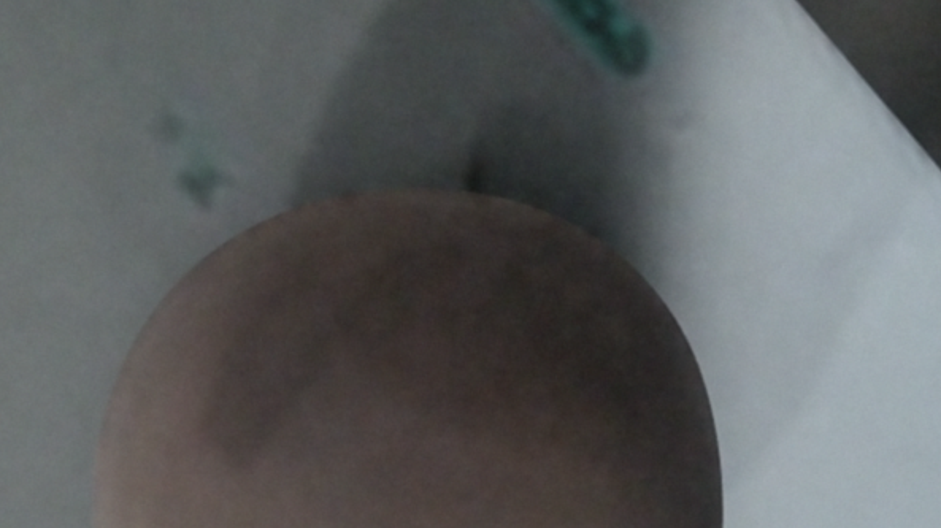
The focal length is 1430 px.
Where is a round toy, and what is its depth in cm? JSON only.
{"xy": [494, 470], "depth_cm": 16.6}
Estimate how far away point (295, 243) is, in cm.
18.2
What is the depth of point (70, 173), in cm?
23.4
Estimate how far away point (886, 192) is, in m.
0.238
